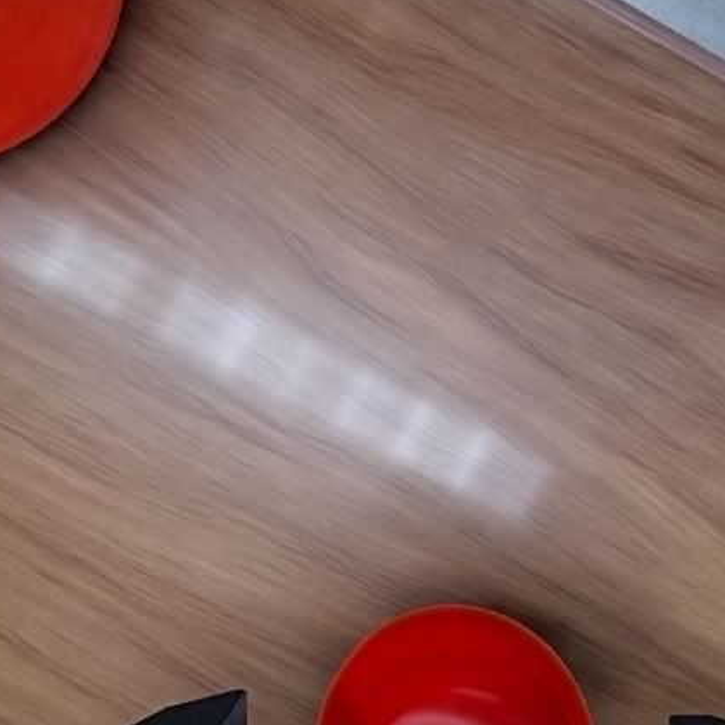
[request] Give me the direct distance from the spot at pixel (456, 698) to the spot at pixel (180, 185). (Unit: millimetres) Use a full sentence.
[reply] As the crow flies, the spot at pixel (456, 698) to the spot at pixel (180, 185) is 107mm.
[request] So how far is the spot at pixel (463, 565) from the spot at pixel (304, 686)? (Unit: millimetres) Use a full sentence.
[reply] The actual distance between the spot at pixel (463, 565) and the spot at pixel (304, 686) is close to 39mm.
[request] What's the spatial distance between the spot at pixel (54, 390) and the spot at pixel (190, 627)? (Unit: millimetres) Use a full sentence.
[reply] The real-world distance between the spot at pixel (54, 390) and the spot at pixel (190, 627) is approximately 54mm.
